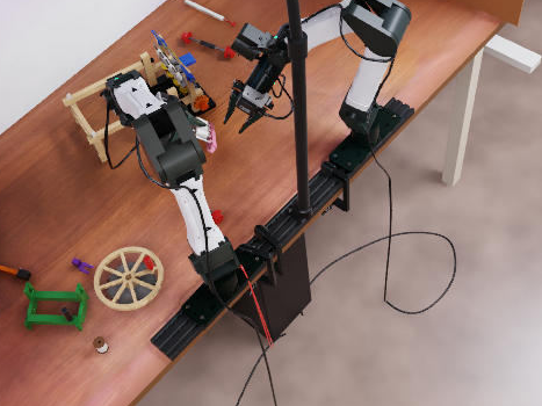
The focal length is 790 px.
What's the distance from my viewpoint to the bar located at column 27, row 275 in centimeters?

175

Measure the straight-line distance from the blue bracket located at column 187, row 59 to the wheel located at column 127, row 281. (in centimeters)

58

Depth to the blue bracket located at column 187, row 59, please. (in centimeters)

193

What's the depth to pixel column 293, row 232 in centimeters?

175

